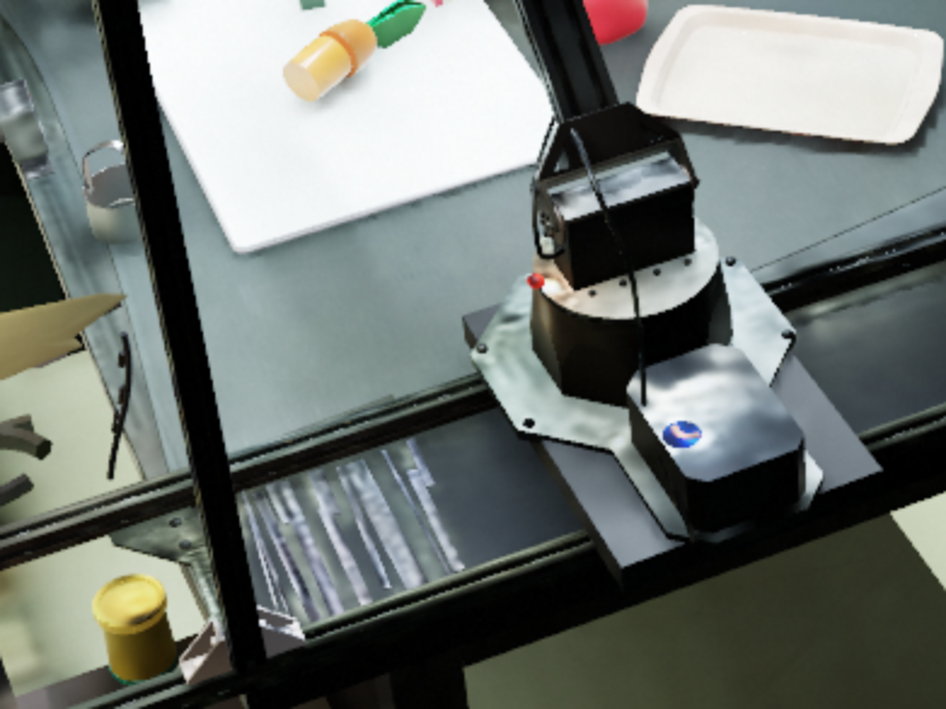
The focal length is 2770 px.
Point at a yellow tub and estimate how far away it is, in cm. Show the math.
Pixel: (151, 656)
Edges: (104, 637), (166, 619)
Size in the image = √((166 - 104)² + (637 - 619)²) = 65 px
Actual size ≈ 4.4 cm
Depth = focal length · actual size / size in the image = 2770 · 4.4 / 65 = 187.5 cm
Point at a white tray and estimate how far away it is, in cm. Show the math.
Pixel: (816, 78)
Edges: (648, 57), (938, 91)
Size in the image = √((938 - 648)² + (91 - 57)²) = 292 px
Actual size ≈ 23.1 cm
Depth = focal length · actual size / size in the image = 2770 · 23.1 / 292 = 219.1 cm
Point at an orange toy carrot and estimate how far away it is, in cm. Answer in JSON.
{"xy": [393, 20], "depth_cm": 222.0}
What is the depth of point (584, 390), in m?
1.825
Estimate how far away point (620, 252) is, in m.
1.802
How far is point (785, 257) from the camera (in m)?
2.004
